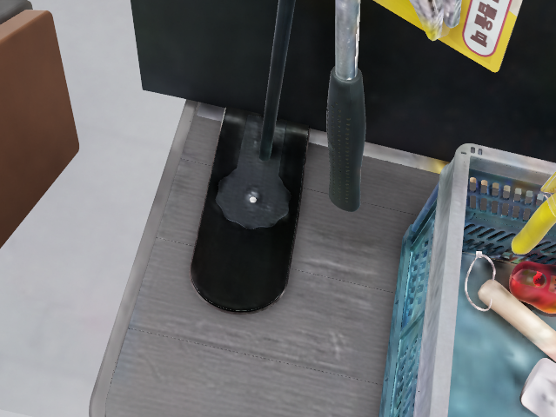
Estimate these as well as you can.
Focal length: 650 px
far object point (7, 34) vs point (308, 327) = Point (308, 327).
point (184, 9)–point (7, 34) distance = 18 inches.
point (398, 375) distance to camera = 19 inches.
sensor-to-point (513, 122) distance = 21 inches.
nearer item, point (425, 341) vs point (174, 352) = Point (425, 341).
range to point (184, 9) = 20 inches.
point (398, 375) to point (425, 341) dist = 4 inches.
